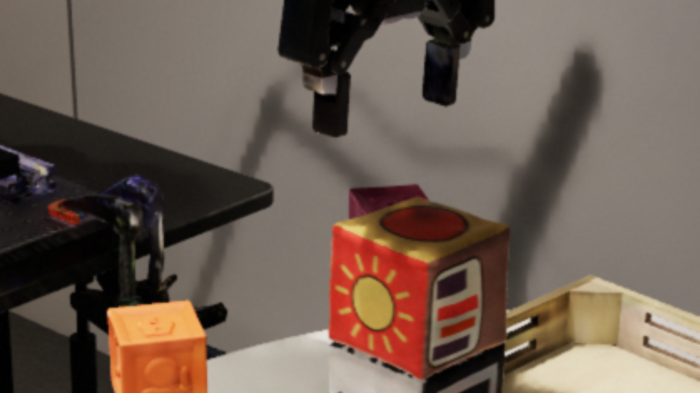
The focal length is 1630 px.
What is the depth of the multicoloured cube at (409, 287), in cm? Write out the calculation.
Real size ≈ 10.3 cm
Edges: (331, 285), (505, 291)
Size in the image = √((505 − 331)² + (291 − 285)²) = 174 px
Depth = focal length × real size ÷ size in the image = 1630 × 10.3 ÷ 174 = 96.5 cm
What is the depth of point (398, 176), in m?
2.329
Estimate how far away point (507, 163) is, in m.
2.188
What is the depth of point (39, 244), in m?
1.386
